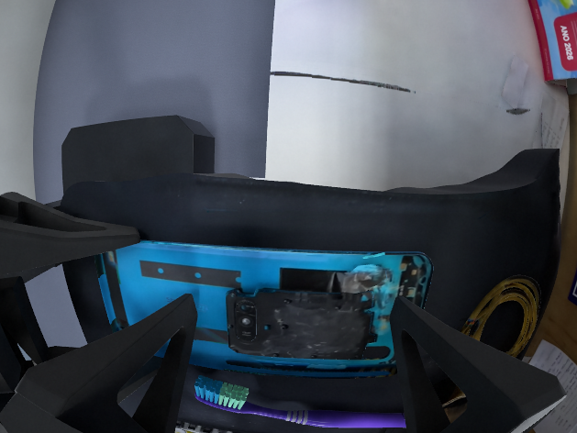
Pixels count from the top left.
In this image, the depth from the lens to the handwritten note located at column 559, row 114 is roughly 0.21 metres.
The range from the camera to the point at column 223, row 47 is 0.88 metres.
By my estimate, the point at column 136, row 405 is 0.15 metres from the camera.
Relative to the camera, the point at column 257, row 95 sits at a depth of 0.93 metres.
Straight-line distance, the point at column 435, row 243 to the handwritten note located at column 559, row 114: 0.36 metres.
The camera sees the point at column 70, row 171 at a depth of 0.77 metres.
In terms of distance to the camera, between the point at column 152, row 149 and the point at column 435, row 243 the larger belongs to the point at column 152, row 149.
